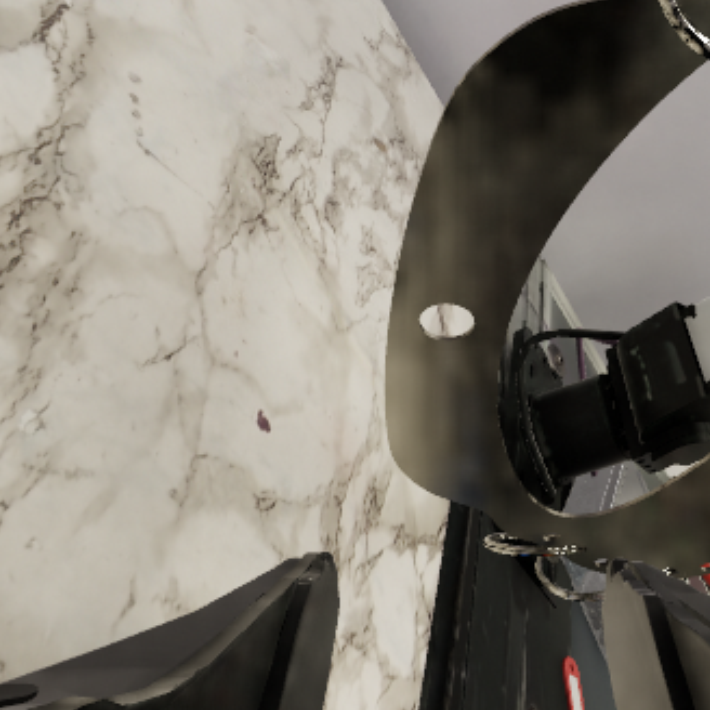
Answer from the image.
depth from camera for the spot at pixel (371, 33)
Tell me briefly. 60 centimeters or so.
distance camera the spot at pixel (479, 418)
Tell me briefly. Roughly 14 centimeters from the viewpoint.
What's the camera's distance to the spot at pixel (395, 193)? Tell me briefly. The spot at pixel (395, 193) sits about 54 centimeters away.
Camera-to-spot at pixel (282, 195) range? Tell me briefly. 41 centimeters from the camera.
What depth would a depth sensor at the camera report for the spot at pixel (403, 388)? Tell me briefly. Looks like 14 centimeters.
